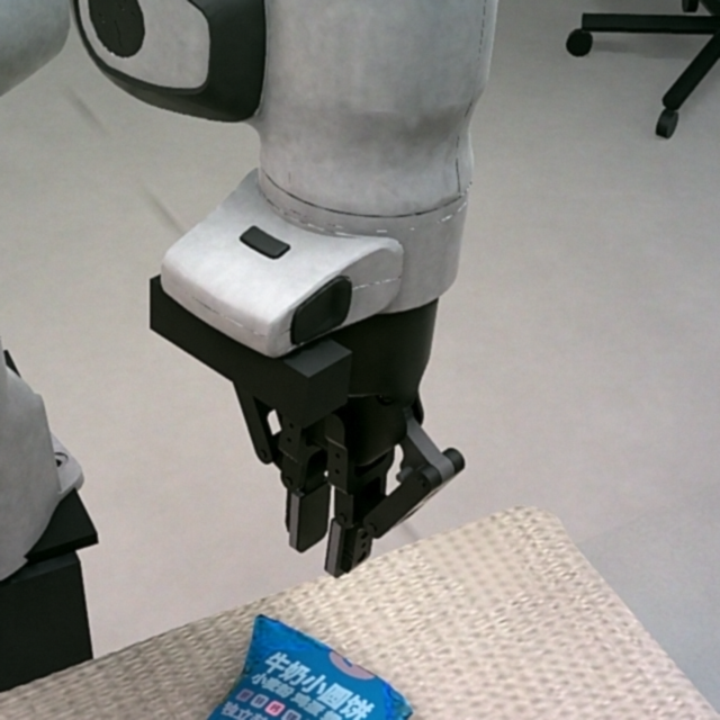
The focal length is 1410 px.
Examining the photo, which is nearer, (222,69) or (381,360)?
(222,69)

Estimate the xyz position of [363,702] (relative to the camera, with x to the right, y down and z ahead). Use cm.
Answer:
(0.2, 18.9, 77.9)

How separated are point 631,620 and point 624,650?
0.025m

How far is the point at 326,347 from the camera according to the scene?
1.807ft

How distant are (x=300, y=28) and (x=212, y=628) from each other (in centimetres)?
43.9

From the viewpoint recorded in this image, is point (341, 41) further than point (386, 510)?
No

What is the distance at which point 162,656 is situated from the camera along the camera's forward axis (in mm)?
825

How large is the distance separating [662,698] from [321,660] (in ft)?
0.651

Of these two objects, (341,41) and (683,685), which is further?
(683,685)

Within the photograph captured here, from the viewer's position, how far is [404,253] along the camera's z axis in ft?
1.826

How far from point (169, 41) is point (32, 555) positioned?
437 millimetres

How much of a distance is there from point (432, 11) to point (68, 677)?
1.567 feet

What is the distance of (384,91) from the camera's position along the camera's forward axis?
0.513m

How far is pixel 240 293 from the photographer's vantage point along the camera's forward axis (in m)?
0.534

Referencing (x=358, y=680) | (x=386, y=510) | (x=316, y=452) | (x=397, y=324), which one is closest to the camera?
(x=397, y=324)

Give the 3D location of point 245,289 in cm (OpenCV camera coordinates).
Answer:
(-4.3, -2.7, 53.5)

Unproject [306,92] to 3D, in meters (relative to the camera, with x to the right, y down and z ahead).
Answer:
(-0.020, -0.099, 0.522)

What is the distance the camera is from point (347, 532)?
0.676 meters

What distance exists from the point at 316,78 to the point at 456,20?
0.055m

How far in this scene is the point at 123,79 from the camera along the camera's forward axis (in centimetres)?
55.7

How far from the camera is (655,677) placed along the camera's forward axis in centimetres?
82.5

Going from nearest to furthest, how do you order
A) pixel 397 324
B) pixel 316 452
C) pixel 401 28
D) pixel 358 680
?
pixel 401 28
pixel 397 324
pixel 316 452
pixel 358 680

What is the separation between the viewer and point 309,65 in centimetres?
51.6
